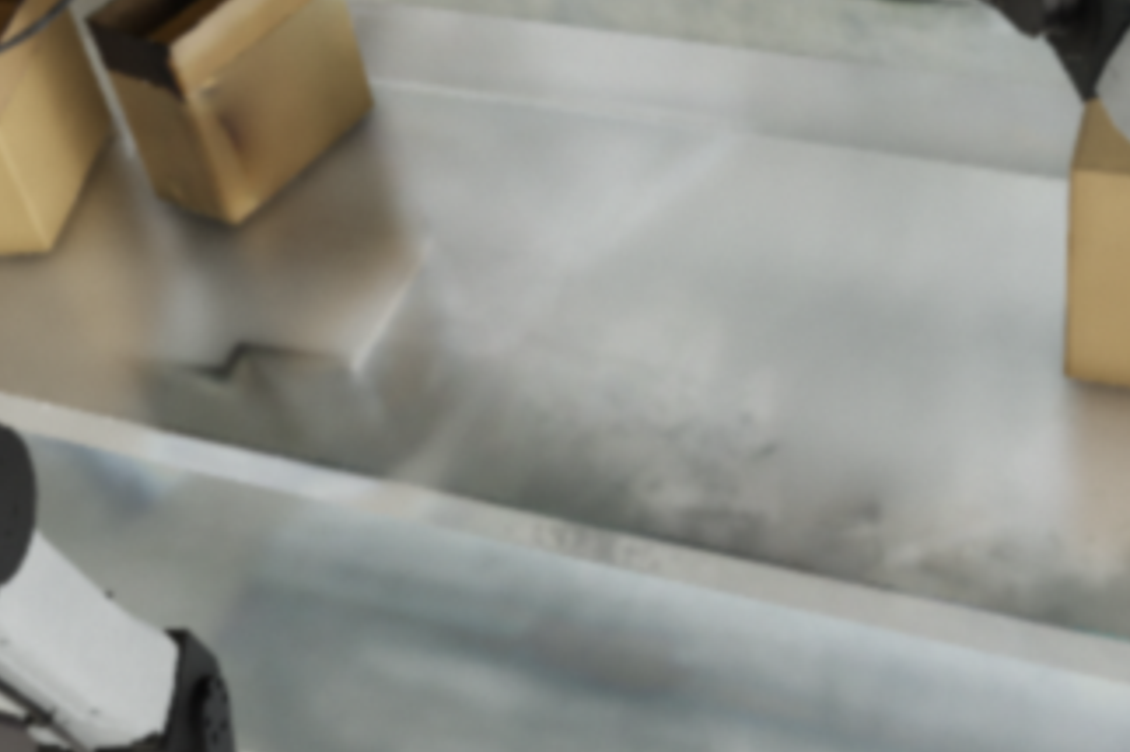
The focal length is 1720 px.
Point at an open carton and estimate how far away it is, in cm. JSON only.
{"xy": [169, 57], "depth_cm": 118.2}
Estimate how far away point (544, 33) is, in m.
1.342
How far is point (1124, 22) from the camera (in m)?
0.558
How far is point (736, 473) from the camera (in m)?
1.050
